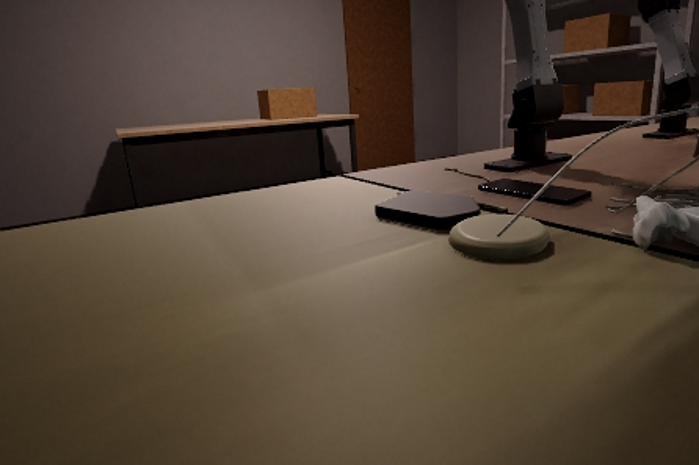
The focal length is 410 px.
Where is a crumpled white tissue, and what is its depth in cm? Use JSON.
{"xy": [646, 227], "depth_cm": 38.4}
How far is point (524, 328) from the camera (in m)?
0.273
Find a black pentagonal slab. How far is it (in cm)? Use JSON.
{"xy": [398, 209], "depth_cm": 51.2}
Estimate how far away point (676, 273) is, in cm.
33.9
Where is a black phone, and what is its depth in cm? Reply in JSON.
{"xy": [527, 193], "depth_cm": 57.8}
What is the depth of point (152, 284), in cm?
37.1
